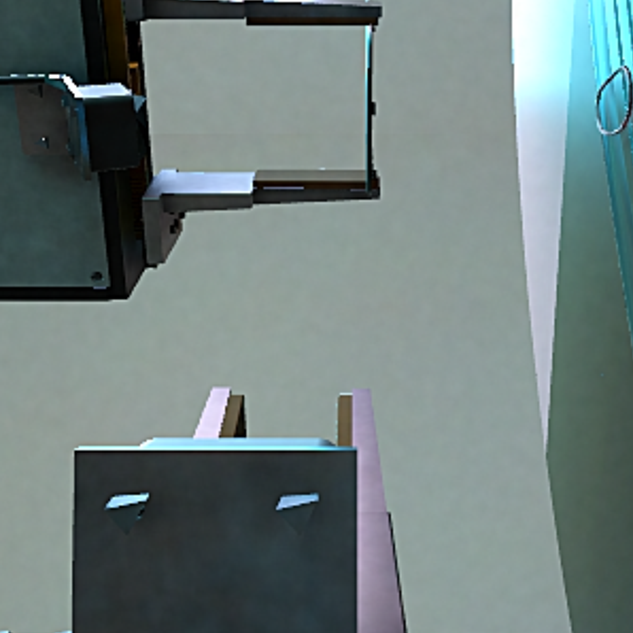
Q: Guess how far point (234, 519) is from the lens. Measure in cm.
A: It's 9.0cm away.
Q: Measure how far point (52, 107) and point (154, 512) are from each other. Measure in cm.
A: Around 25.4cm, point to point.
Q: Which is more close to camera, point (597, 602) or point (154, 512)?
A: Pretty sure it's point (154, 512).
Q: What's the camera's distance to point (134, 557)? Measure in cm.
A: Close to 9.0cm.
